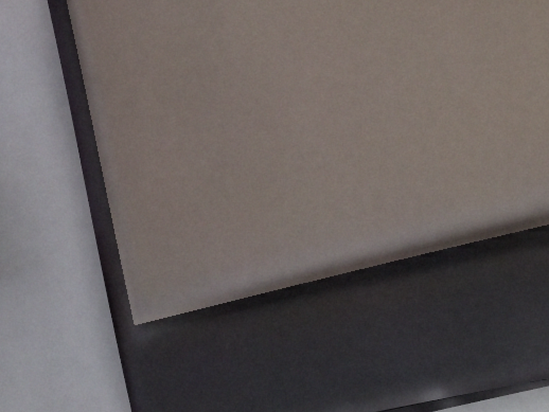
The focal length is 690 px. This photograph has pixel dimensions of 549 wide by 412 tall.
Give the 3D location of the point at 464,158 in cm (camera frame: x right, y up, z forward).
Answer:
(4.2, 1.0, 15.3)

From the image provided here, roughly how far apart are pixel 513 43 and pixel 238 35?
0.062m

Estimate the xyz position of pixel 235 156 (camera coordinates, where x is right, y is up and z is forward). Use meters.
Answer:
(-0.009, 0.012, 0.165)

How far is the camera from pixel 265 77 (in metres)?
0.163

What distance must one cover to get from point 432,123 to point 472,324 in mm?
46

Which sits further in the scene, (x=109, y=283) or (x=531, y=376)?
(x=109, y=283)

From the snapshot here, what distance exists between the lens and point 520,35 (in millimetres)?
148

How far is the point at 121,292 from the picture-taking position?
172mm

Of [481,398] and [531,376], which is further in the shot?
[481,398]

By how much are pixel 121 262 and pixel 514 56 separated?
102 millimetres

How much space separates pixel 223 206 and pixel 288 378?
44mm

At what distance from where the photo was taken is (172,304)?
168 mm

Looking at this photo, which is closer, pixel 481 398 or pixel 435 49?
pixel 435 49

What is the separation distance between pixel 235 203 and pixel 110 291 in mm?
39

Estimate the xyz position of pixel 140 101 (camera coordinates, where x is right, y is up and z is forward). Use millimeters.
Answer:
(-33, 26, 170)

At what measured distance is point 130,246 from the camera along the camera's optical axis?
0.558 ft

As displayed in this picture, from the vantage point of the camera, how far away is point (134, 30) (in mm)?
171

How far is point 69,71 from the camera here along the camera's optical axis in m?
0.177

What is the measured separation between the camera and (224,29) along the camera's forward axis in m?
0.166

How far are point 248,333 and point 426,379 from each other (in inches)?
1.67

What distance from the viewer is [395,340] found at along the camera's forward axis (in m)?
0.159
